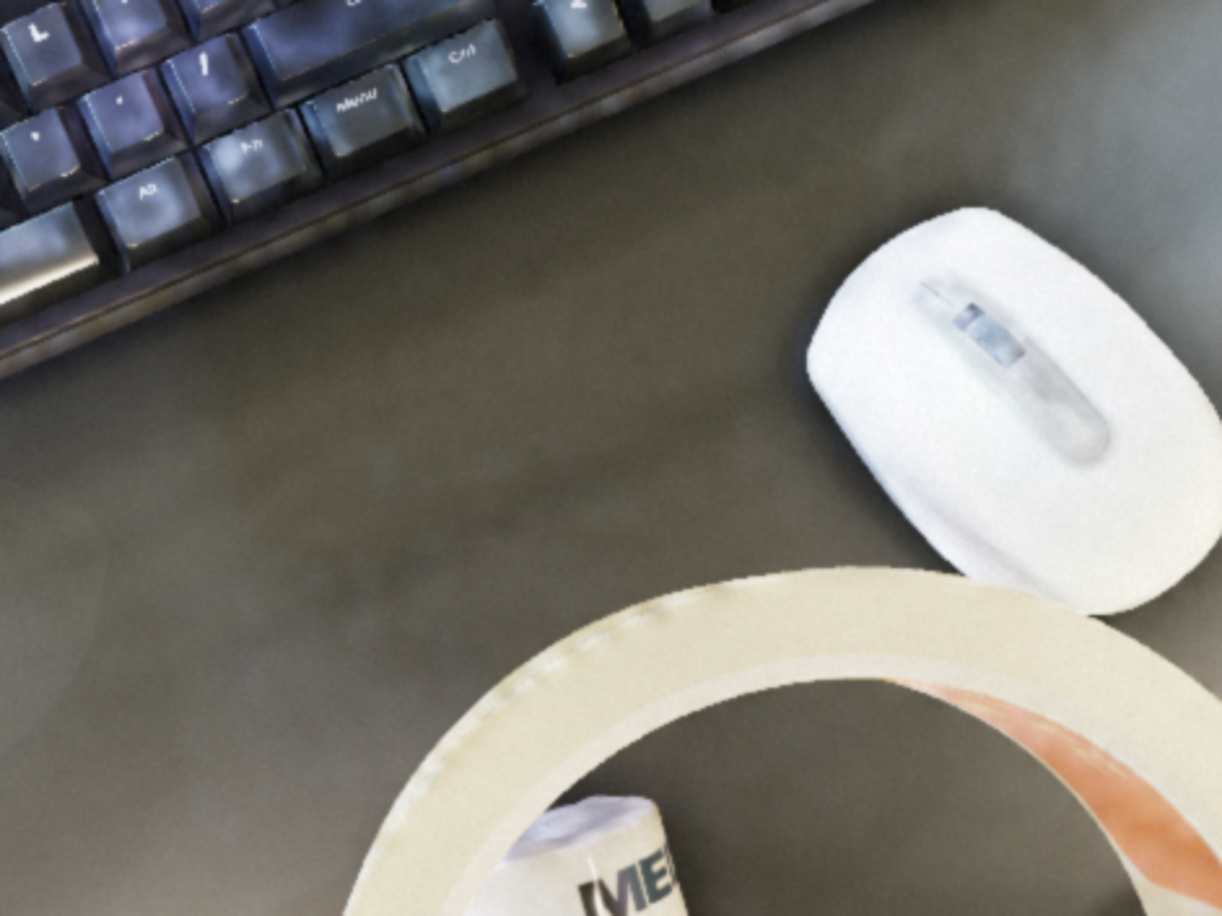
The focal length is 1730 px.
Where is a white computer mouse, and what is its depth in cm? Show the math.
Pixel: (969, 333)
Edges: (864, 259), (1182, 578)
Apparent size = √((1182 - 864)² + (578 - 259)²) = 450 px
True size ≈ 9.8 cm
Distance = focal length · true size / apparent size = 1730 · 9.8 / 450 = 37.7 cm
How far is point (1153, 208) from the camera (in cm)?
39.4
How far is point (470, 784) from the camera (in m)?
0.14
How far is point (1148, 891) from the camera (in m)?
0.17
